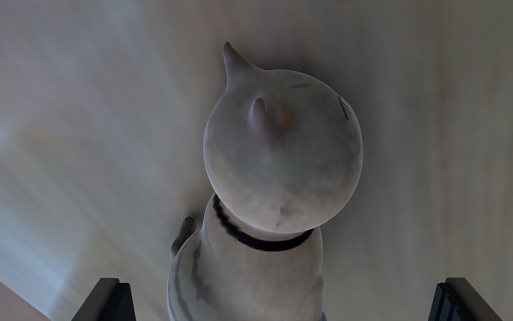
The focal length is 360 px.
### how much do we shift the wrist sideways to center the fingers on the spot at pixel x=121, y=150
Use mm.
Maybe 58 mm to the left.

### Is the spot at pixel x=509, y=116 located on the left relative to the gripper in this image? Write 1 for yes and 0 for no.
0

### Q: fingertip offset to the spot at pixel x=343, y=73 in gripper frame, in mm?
It's 22 mm to the right, 51 mm up and 37 mm forward.

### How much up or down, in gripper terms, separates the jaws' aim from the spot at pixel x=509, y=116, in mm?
Go 36 mm up.

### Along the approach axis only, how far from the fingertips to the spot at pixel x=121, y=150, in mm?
I'd say 45 mm.

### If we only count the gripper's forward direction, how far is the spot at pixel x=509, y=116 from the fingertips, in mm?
Approx. 42 mm.

